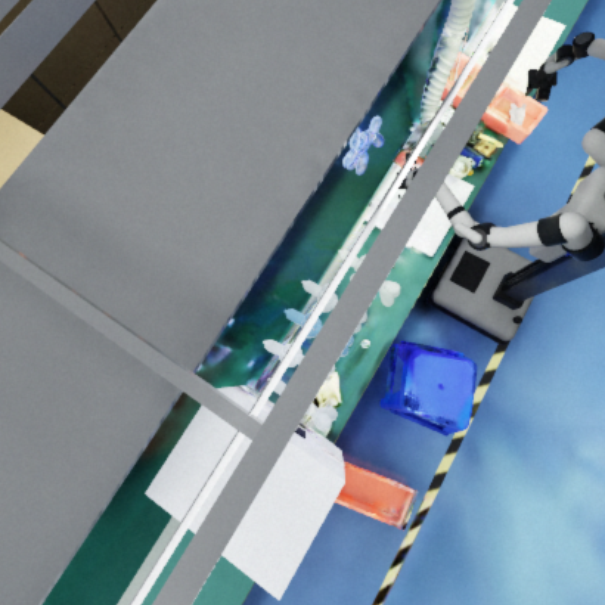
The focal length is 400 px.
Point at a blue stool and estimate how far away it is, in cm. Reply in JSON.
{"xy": [433, 397], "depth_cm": 184.9}
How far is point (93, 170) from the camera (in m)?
0.966
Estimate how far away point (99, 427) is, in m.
0.812
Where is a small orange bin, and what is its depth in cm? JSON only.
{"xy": [394, 512], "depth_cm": 213.5}
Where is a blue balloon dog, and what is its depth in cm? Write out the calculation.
Pixel: (360, 137)
Endpoints: (348, 169), (382, 119)
Span in pixels = √((382 - 348)² + (169 - 119)²) = 60 px
Physical span ≈ 24.7 cm
Distance = focal length · physical span / span in pixels = 400 · 24.7 / 60 = 164.7 cm
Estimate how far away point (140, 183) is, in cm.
94.7
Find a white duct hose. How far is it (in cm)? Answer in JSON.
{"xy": [449, 53], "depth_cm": 162.9}
